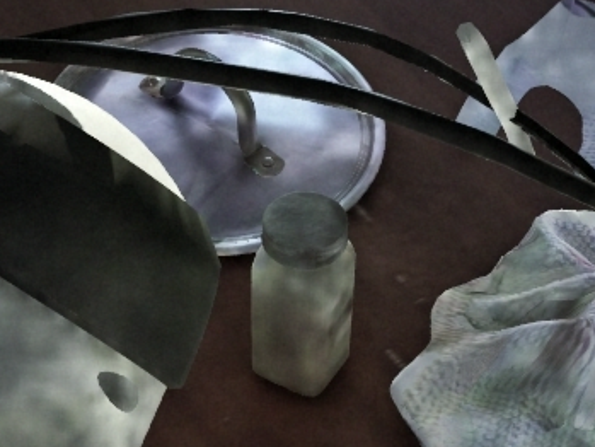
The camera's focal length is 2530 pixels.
how far away is the point at (x=12, y=289) from the camera in this shot
(1) 1.8 feet
(2) 4.0 feet

1

how far away is the small jar at (x=300, y=347) from the camera in this shot
(1) 4.1 feet
(2) 2.7 feet

1

how far away is the point at (x=563, y=398) from the camera in this shot
(1) 4.0 feet
(2) 0.9 feet
(3) 1.5 feet
(4) 2.4 feet

1

how far away is the point at (x=290, y=406) from the camera in this shot
(1) 6.5 feet
(2) 4.2 feet

2

how far away is the point at (x=370, y=12) from the camera in this shot
(1) 4.9 feet
(2) 1.4 feet
(3) 2.1 feet
(4) 3.2 feet

1

how far away is the point at (x=115, y=48) from the camera in this shot
(1) 0.9 feet
(2) 1.9 feet
(3) 2.9 feet
(4) 1.3 feet

2

How far apart are the small jar at (x=300, y=347) and the point at (x=370, y=12) in real space, point to point?
(1) 1.0 feet
(2) 0.5 feet

1

